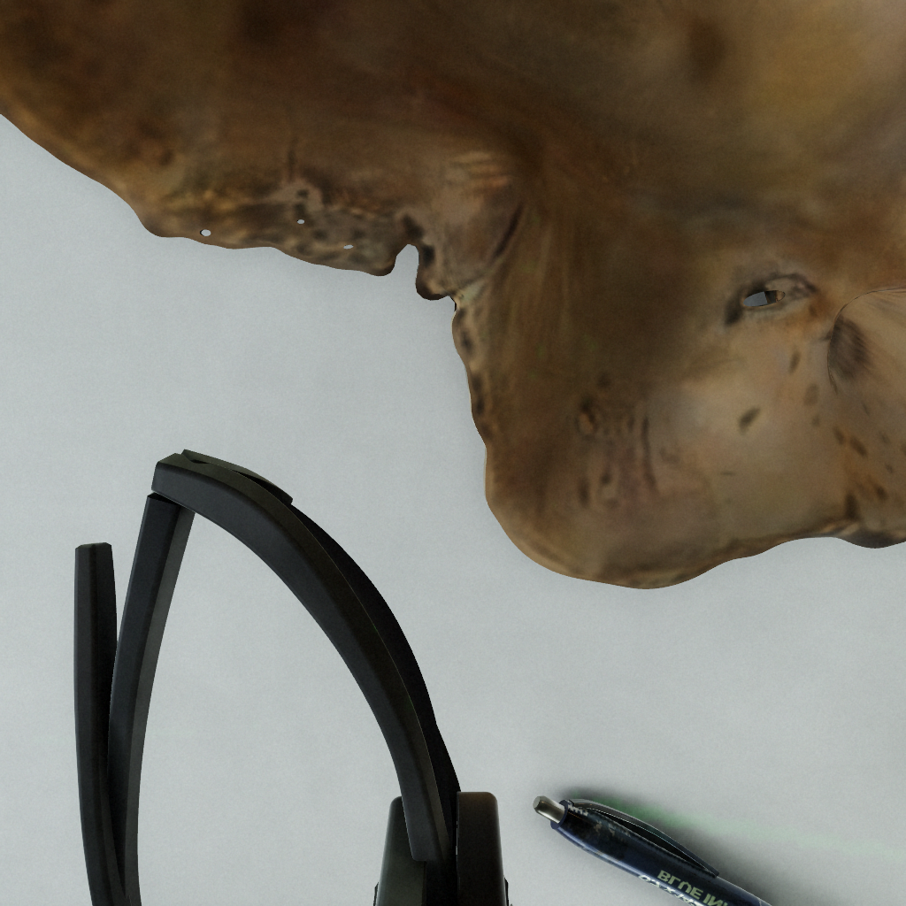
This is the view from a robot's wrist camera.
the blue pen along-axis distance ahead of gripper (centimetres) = 9.3
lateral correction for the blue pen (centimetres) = 6.7 to the right
